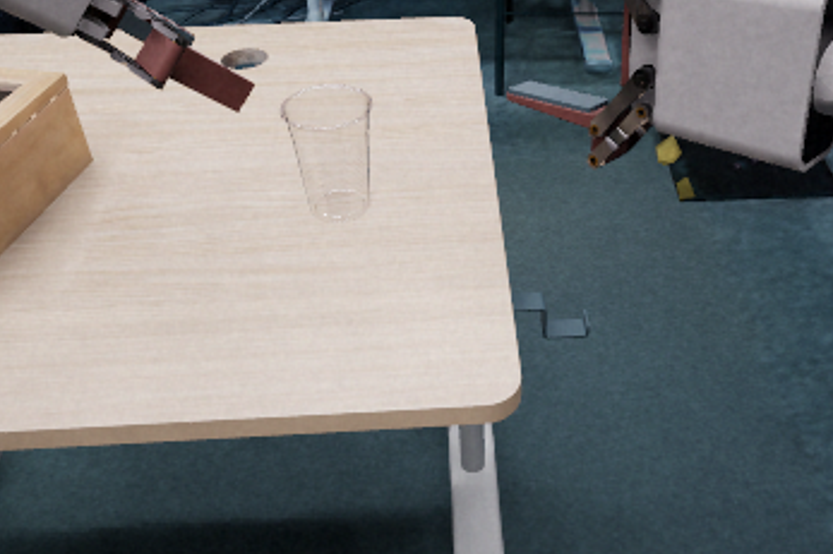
**What width must the gripper clear to close on the clear plastic cup?**
About 57mm.

**The clear plastic cup is how far from the camera?**
About 710mm.

**What's the span of the clear plastic cup along its longest direction?**
About 109mm.

